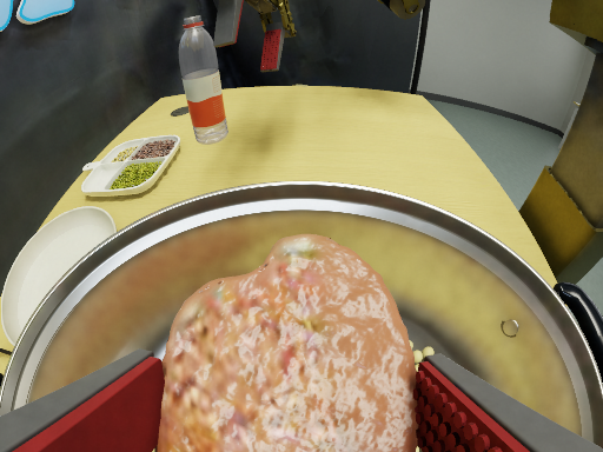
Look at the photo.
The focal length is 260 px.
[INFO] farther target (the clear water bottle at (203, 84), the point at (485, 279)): The clear water bottle at (203, 84).
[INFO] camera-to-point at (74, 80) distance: 14.5 inches.
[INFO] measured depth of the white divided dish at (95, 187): 13.9 inches.
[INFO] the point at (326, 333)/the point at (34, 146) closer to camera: The point at (326, 333).
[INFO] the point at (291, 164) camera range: 14.9 inches.
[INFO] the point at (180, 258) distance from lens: 5.2 inches.
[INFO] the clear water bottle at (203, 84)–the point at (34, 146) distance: 14.6 inches.
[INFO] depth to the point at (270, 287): 2.9 inches.
